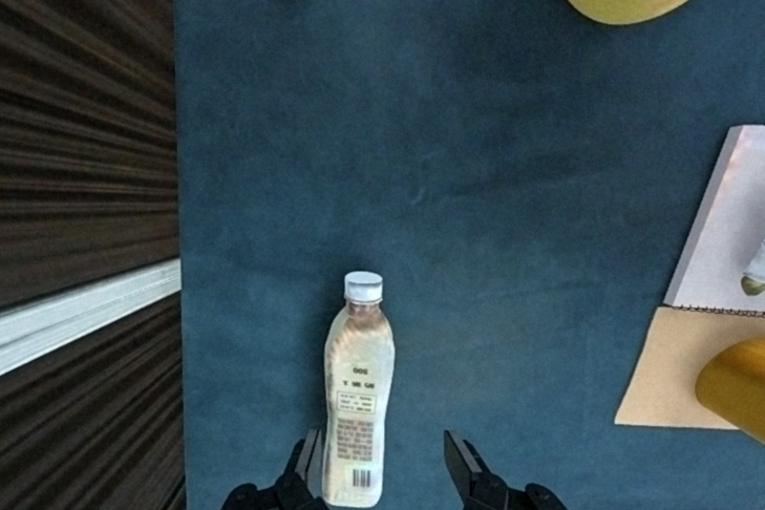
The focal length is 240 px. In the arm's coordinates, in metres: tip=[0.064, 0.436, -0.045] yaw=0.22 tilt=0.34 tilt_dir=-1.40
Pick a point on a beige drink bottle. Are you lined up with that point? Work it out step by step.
Beige drink bottle: pixel (362, 421)
Where the gripper would land: (378, 396)
Gap right in the picture: about -0.013 m
Gap up in the picture: about -0.027 m
Picture right, in the arm's axes = (cos(yaw), sin(yaw)) = (cos(0.22), sin(0.22)) = (0.976, 0.218)
Picture up, in the arm's axes = (-sin(yaw), cos(yaw)) = (-0.218, 0.976)
Move = gap right * picture right + gap up * picture up = -0.013 * (0.976, 0.218) + (-0.027) * (-0.218, 0.976) = (-0.007, -0.029) m
Target = tip + move = (0.064, 0.436) + (-0.007, -0.029) = (0.057, 0.407) m
Distance to move = sqrt((-0.007)^2 + (-0.029)^2) = 0.030 m
Lined up (within 0.02 m)? 0.030 >= 0.02, so no
